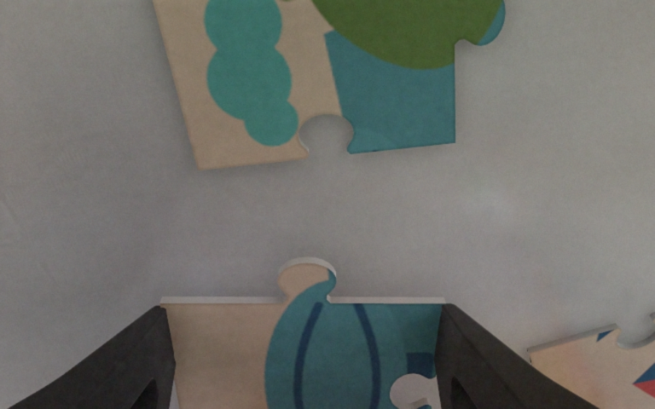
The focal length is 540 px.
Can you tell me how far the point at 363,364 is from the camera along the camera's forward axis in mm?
118

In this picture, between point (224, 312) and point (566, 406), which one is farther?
point (224, 312)

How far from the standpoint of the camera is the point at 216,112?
4.48 inches

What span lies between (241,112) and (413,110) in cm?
3.6

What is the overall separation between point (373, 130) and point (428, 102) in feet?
0.042

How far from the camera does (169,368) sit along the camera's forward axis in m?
0.111

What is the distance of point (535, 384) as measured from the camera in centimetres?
7.7

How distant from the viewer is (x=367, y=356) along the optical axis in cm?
11.6

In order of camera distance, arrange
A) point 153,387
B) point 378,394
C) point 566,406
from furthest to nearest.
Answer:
point 378,394
point 153,387
point 566,406

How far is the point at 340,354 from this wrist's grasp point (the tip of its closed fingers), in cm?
1.0

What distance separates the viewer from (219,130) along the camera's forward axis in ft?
0.380

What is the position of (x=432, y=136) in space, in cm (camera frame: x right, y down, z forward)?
(2.3, -1.5, 11.8)

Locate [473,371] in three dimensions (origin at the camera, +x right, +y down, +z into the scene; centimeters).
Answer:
(2.4, 2.8, 9.0)

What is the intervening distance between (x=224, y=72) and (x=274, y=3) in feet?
0.056

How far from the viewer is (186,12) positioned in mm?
103

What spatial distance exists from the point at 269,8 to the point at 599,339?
125 millimetres

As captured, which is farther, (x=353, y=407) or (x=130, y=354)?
(x=353, y=407)

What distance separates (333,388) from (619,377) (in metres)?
0.093

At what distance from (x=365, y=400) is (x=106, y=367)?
6.2cm

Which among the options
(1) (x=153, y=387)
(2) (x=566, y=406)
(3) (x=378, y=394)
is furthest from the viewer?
(3) (x=378, y=394)

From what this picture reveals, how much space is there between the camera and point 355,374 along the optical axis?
11.9 centimetres

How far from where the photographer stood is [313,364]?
11.7 centimetres

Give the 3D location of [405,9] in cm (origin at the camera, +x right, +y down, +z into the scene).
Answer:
(1.5, -3.8, 10.5)

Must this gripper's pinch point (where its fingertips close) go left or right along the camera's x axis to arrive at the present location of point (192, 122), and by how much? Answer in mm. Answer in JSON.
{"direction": "left", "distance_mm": 24}

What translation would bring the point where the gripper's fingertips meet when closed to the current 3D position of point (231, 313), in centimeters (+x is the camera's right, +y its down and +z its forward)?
(-1.5, -0.4, -0.6)

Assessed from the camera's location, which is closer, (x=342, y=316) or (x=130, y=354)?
(x=130, y=354)

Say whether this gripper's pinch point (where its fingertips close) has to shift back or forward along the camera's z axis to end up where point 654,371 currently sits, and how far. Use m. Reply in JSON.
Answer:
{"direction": "forward", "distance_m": 0.044}
